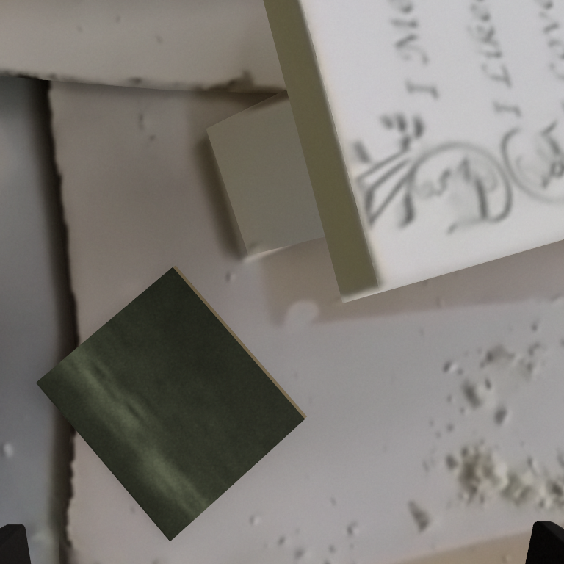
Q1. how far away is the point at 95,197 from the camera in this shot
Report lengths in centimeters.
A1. 23.8 cm

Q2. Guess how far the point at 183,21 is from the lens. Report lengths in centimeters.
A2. 24.1 cm

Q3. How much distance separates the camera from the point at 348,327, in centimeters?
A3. 23.8 cm

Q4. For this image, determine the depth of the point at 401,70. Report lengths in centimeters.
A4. 15.8 cm

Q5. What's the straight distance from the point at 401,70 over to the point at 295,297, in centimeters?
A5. 10.4 cm

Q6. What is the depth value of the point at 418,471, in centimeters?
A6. 23.4 cm

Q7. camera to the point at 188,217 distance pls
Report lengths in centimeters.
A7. 23.9 cm

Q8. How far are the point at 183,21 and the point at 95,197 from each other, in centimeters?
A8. 7.8 cm

